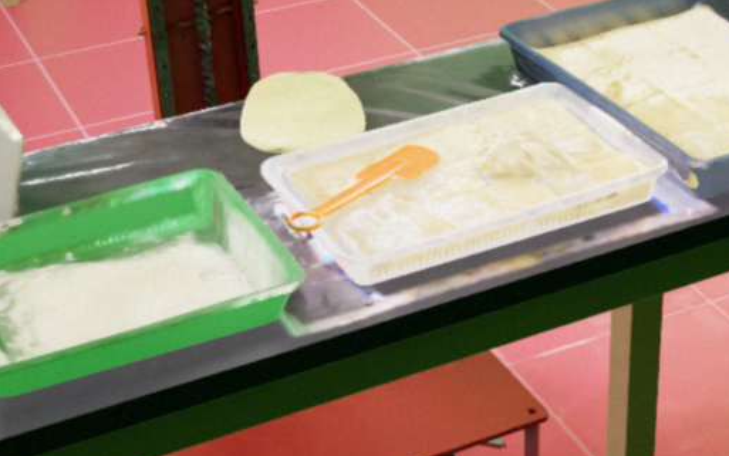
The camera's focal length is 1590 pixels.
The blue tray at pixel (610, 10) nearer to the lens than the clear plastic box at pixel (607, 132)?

No

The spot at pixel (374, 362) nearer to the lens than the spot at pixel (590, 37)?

Yes

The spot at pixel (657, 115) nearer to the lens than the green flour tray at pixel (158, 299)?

No

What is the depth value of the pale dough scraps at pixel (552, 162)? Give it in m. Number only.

1.36

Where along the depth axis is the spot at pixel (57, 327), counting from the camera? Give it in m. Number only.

1.23

